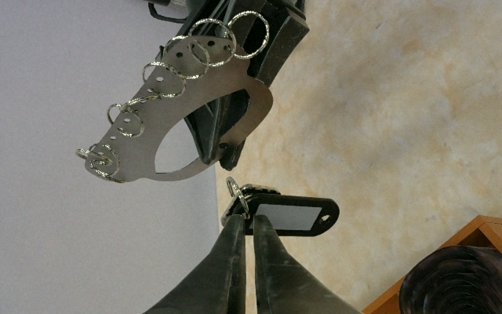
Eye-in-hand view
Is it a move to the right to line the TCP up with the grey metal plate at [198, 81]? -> No
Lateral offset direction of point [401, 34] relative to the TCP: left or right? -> Right, as far as I can tell.
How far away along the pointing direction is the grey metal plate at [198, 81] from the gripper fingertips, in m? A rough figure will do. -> 0.09 m in the pointing direction.
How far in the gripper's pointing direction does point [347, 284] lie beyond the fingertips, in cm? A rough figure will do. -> That'd be 8 cm.
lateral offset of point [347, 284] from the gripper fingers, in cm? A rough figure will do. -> My estimate is 11 cm right.
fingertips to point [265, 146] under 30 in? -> Yes
